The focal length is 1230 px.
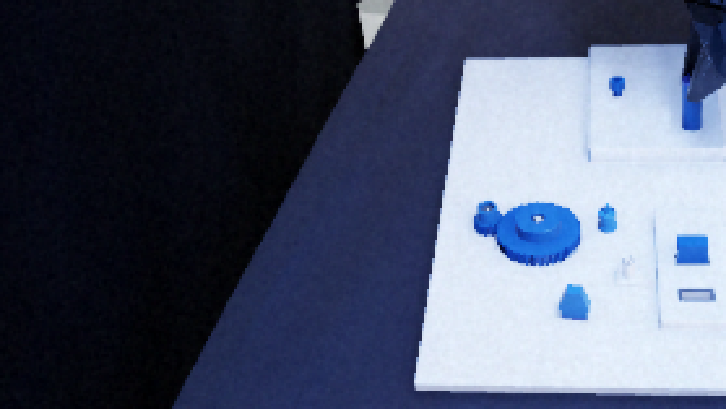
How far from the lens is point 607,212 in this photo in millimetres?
889

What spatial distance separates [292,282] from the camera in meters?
0.909

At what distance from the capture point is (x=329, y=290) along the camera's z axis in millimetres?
898

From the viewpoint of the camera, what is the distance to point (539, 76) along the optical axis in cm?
106.2

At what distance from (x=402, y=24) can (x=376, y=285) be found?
35.9 cm

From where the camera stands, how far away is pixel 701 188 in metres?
0.920

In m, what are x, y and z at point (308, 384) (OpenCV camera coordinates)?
(-0.035, 0.118, 0.831)

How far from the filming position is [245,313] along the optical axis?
0.890 m

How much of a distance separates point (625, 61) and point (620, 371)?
34.2 centimetres

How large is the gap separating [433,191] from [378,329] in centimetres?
15.1

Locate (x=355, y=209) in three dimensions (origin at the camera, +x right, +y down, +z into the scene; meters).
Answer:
(-0.006, 0.004, 0.964)

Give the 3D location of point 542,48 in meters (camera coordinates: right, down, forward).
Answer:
(0.164, -0.143, 1.108)

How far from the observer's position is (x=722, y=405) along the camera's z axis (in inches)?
30.31

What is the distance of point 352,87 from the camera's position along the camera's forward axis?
1096mm

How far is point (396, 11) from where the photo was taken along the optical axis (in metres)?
1.189
